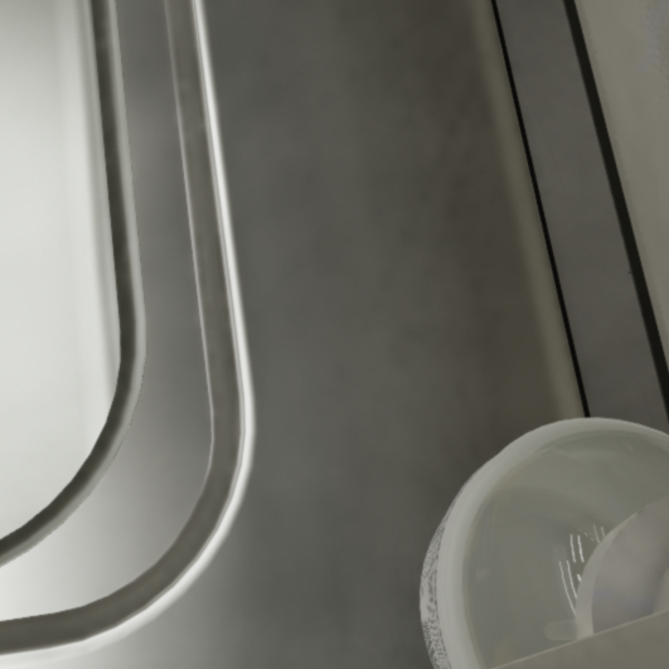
Along the viewing direction, how far away is the surface at [529, 408]? Round it. The surface at [529, 408] is at a depth of 34 centimetres.
how far away is the surface at [435, 502] from the camera in this shot
Round it. The estimated depth of the surface at [435, 502] from the camera is 34 centimetres.
Estimate the distance between the camera and the surface at [334, 282]. Round it. The scene depth at the surface at [334, 282] is 36 centimetres.
distance camera the surface at [570, 48]
Round it. The distance between the camera and the surface at [570, 48] comes out to 38 centimetres.
Say the depth of the surface at [563, 103]. Round it. The surface at [563, 103] appears at a camera distance of 37 centimetres.
Please report the distance between the lens and the surface at [440, 200]. Round it. The camera is separated from the surface at [440, 200] by 36 centimetres.
Can you estimate how far the surface at [334, 282] is from the surface at [435, 502]? Round it. The real-world distance between the surface at [435, 502] and the surface at [334, 282] is approximately 6 centimetres.
camera to the surface at [200, 142] distance pls
Round it. The surface at [200, 142] is at a depth of 38 centimetres.
